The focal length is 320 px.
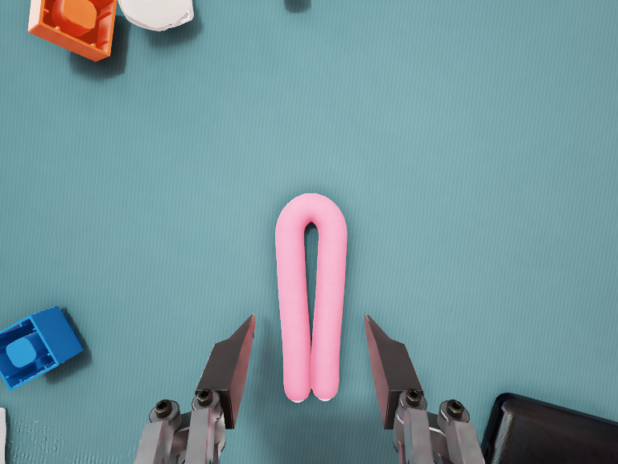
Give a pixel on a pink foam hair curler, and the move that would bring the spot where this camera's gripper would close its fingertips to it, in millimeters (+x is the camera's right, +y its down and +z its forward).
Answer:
(294, 221), offset (-8, -52, 1)

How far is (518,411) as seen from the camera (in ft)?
0.625

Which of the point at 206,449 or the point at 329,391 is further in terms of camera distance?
the point at 329,391

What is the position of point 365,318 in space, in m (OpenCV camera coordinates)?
(0.031, 0.047, 0.172)

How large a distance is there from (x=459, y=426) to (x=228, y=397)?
0.078m

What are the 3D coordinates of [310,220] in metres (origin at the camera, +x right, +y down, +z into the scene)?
(0.001, -0.007, 0.183)

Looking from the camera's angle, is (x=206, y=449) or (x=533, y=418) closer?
(x=206, y=449)

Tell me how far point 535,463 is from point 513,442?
0.019 meters

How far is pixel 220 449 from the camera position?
0.377ft

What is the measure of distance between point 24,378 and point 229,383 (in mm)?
145

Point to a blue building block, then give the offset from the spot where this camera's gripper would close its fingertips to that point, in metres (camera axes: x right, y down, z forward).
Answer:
[18, 354], offset (-0.161, 0.022, -0.002)

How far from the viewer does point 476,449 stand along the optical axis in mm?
87

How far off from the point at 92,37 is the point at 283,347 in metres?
0.214

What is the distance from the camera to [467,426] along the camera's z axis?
9.3 cm

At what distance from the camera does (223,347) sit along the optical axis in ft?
0.452

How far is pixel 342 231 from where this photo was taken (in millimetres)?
180

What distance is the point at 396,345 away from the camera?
13.9cm

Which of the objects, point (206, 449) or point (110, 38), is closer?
point (206, 449)

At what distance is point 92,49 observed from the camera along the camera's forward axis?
17.4 centimetres
